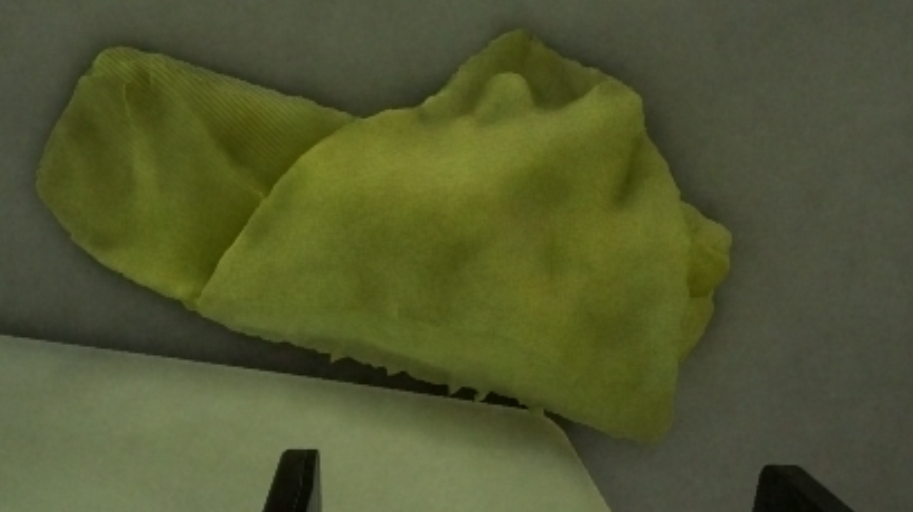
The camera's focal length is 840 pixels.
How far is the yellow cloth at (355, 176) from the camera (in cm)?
29.9
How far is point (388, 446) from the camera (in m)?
0.29
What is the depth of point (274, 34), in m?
0.30
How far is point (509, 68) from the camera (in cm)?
30.2
